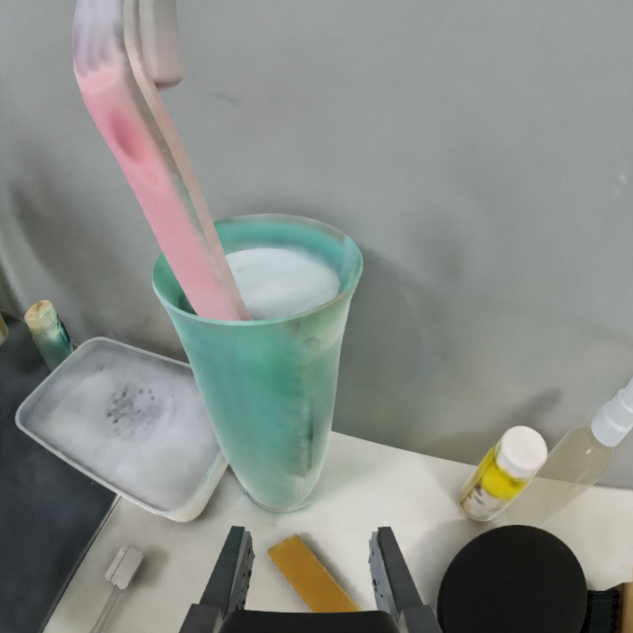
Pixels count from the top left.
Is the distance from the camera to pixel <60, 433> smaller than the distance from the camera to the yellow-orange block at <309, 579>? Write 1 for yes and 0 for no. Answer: 0
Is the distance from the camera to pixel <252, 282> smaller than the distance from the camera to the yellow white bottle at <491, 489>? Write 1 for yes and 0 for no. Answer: 1
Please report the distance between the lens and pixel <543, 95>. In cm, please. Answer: 10.8 cm or so.
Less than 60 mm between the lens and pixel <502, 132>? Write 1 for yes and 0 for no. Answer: 0
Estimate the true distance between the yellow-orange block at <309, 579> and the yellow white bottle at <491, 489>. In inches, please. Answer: About 4.8 in apart.
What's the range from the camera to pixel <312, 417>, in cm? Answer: 15.4 cm, roughly.
